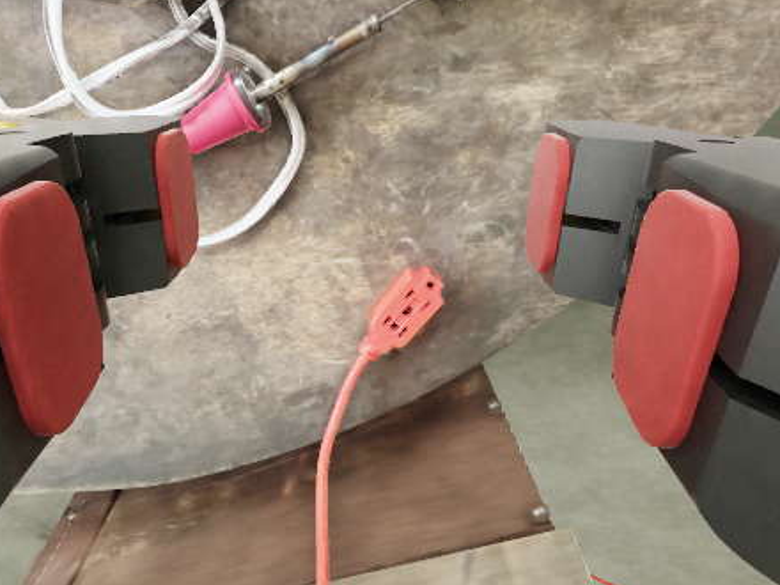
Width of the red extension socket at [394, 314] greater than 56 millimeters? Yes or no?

no

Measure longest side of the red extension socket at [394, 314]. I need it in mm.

approx. 68 millimeters

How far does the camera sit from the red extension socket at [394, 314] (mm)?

approx. 325 millimeters

